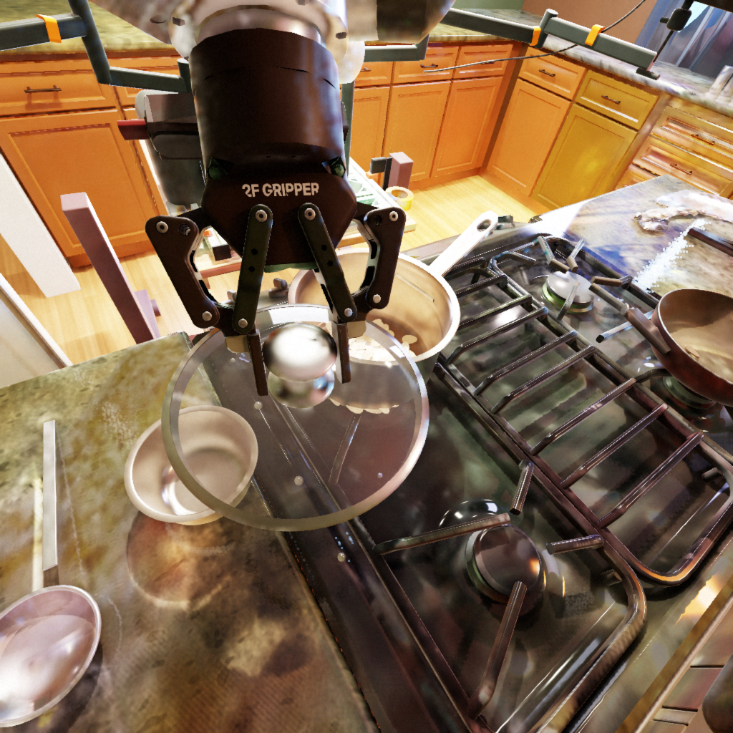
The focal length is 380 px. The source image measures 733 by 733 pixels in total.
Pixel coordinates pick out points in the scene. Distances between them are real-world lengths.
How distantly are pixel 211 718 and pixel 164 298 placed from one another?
187.8 centimetres

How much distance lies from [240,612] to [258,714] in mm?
75

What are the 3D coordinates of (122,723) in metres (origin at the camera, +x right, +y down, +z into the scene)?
(-0.192, 0.281, 0.298)

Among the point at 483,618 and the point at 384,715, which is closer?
the point at 384,715

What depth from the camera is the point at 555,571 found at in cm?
40.5

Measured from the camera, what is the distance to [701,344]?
571mm

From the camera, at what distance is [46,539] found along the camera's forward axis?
351 mm

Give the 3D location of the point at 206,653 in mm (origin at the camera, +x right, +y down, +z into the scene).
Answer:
(-139, 250, 330)

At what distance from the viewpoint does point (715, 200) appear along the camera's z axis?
101.8 cm

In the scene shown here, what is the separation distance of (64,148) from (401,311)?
178.6cm

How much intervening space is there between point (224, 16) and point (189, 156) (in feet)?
0.39

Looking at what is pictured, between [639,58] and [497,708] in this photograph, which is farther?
[639,58]

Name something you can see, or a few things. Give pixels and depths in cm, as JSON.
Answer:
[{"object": "brown frying pan", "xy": [693, 354], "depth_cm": 54.6}, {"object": "stove grate", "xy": [554, 718], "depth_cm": 30.6}]

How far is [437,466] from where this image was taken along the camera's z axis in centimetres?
47.0

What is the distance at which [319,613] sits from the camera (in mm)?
359

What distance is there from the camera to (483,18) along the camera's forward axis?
0.81 meters

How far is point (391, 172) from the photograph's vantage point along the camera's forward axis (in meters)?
1.41
